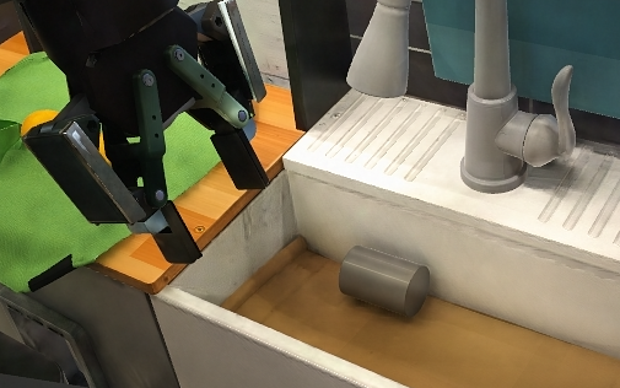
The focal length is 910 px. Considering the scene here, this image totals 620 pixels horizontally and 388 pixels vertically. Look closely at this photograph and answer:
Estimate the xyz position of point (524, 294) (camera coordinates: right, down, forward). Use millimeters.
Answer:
(161, 75, 677)

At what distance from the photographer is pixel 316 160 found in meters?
0.730

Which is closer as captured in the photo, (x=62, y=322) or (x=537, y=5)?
(x=537, y=5)

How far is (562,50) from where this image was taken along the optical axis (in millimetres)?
624

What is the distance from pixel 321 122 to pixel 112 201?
36.3 centimetres

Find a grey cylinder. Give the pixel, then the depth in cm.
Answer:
[394, 275], 70.1 cm

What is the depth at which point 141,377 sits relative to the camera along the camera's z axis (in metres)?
0.766

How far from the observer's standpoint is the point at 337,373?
0.575m

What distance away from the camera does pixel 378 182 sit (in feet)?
2.287

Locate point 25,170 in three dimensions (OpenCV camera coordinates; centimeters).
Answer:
(-24.1, -2.0, 77.0)

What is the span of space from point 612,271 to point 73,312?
1.436 feet

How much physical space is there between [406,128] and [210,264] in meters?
0.198

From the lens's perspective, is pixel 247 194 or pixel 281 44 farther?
pixel 281 44

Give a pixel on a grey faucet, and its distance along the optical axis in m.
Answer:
(386, 62), 0.546 m

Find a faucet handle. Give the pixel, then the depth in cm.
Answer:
(540, 140), 62.2 cm

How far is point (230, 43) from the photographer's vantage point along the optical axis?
0.497 m

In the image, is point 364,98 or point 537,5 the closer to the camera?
point 537,5

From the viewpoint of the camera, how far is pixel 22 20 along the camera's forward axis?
90.9 centimetres

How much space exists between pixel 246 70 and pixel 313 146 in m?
0.250

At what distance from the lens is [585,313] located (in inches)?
25.74
